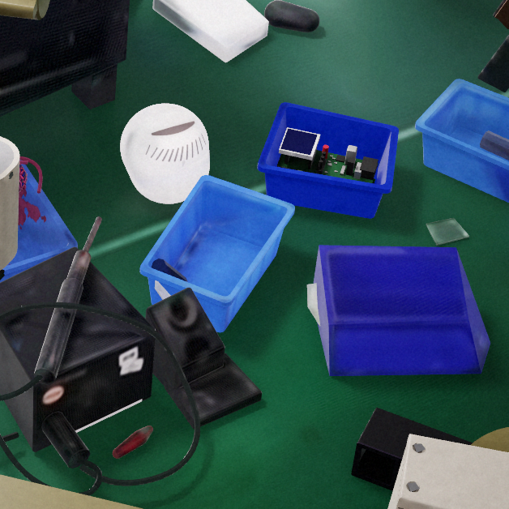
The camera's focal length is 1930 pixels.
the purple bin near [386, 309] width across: 0.14 meters.
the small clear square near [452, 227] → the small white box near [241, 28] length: 0.33 meters.
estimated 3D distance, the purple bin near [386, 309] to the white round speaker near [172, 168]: 0.25 meters.
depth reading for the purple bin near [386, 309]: 1.62 meters.
